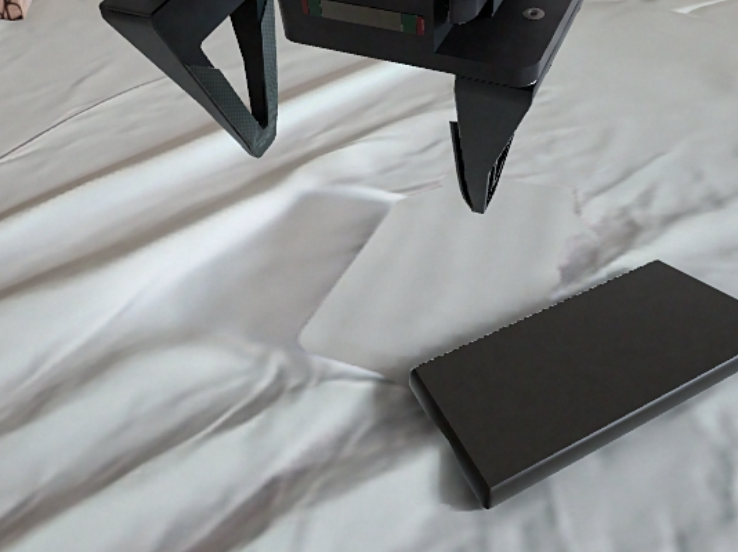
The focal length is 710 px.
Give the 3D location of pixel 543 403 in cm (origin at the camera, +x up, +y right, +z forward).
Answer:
(-5.2, 7.1, 28.7)

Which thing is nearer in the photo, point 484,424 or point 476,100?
point 476,100

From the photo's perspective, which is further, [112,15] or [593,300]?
[593,300]

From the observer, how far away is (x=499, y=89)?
0.176 metres

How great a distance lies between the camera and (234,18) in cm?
26.1

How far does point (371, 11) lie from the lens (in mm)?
174

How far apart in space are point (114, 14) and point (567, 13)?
0.437ft

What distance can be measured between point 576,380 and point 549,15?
167 millimetres

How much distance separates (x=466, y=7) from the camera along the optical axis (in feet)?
0.546

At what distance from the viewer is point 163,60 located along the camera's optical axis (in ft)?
0.755

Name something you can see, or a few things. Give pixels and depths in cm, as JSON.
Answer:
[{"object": "flat black slab", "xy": [654, 341], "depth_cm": 32.0}]

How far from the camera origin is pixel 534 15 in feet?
0.597

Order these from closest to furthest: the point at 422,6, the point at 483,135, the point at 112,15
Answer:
the point at 422,6 < the point at 483,135 < the point at 112,15

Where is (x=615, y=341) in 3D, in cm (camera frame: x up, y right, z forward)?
(-3.0, 11.2, 31.9)

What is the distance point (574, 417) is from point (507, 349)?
0.045 meters

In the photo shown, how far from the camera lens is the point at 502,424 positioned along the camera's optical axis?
27.8cm

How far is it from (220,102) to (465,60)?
0.342 ft

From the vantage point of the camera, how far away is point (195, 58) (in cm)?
23.2
